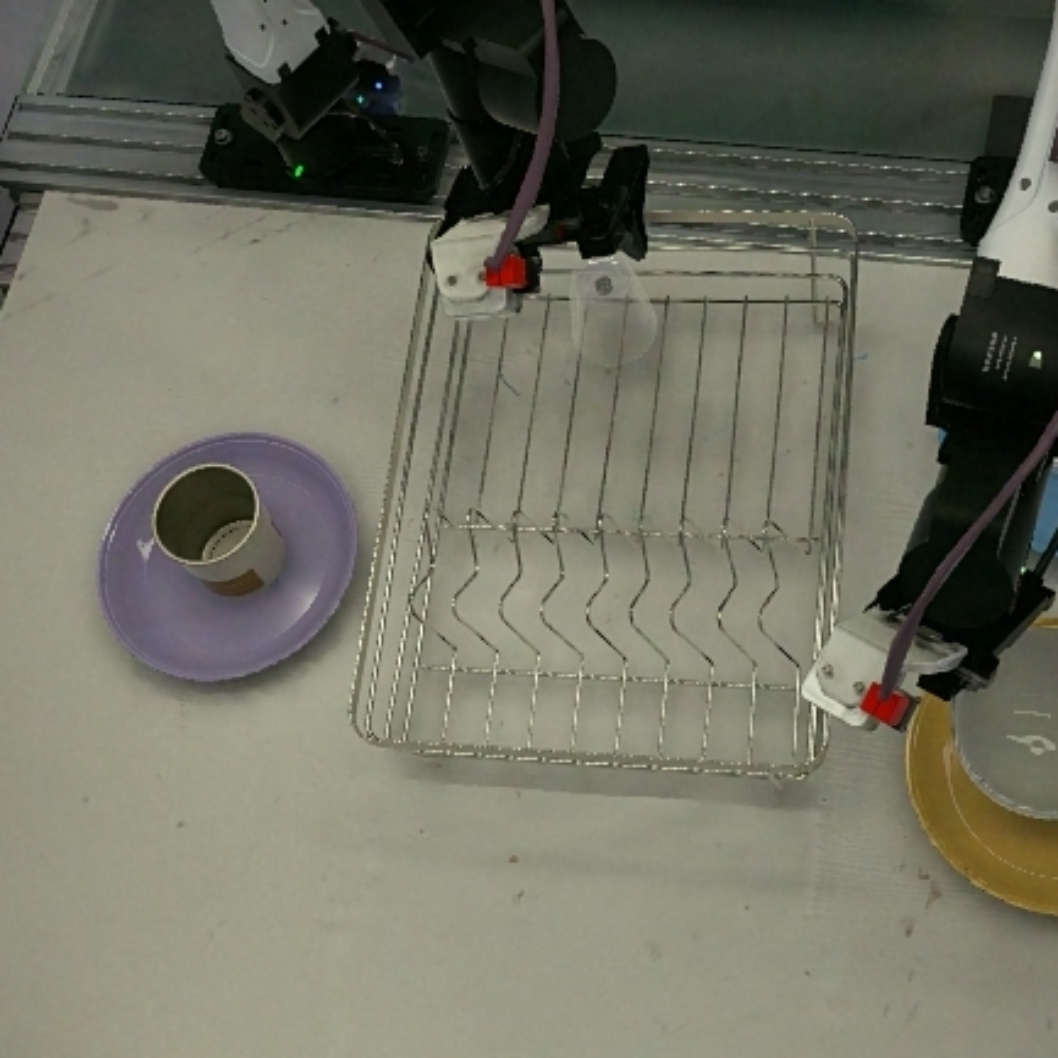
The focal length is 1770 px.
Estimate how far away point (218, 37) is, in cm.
149.7
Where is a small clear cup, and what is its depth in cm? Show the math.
Location: (621, 304)
Edges: (571, 318), (649, 302)
Size in pixels = √((649 - 571)² + (318 - 302)²) = 80 px
Actual size ≈ 5.7 cm
Distance from the camera = focal length · actual size / size in pixels = 1770 · 5.7 / 80 = 126.1 cm
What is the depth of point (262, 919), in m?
1.187
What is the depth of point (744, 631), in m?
1.214
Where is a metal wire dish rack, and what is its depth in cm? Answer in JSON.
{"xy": [636, 763], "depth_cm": 108.5}
